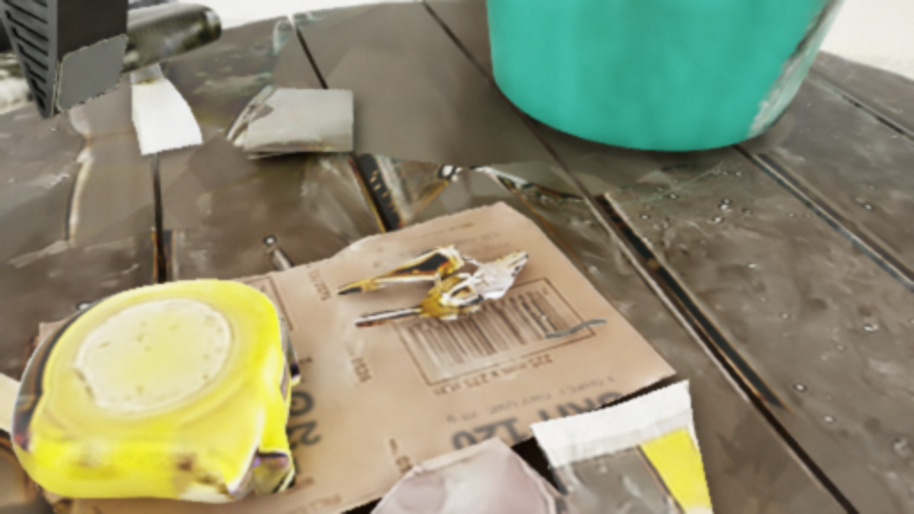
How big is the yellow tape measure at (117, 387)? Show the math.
Physical size ≈ 8.1 cm
Edge pixels: (19, 384), (290, 394)
Size in the image = √((290 - 19)² + (394 - 384)²) = 271 px
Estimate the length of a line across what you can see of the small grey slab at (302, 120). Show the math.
Physical size ≈ 6.0 cm
Edge pixels: (249, 120), (351, 120)
Size in the image = 351 - 249 = 102 px
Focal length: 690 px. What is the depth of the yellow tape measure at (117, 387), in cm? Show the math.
Depth = focal length × physical size / size in the image = 690 × 8.1 / 271 = 20.6 cm
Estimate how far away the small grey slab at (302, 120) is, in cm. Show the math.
Depth = focal length × physical size / size in the image = 690 × 6.0 / 102 = 40.6 cm
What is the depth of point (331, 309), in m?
0.288
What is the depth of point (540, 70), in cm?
39.2
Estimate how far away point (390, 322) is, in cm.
27.9
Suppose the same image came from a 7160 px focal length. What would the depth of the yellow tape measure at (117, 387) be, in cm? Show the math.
Depth = focal length × physical size / size in the image = 7160 × 8.1 / 271 = 214.0 cm
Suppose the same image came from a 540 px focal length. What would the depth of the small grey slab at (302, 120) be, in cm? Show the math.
Depth = focal length × physical size / size in the image = 540 × 6.0 / 102 = 31.8 cm
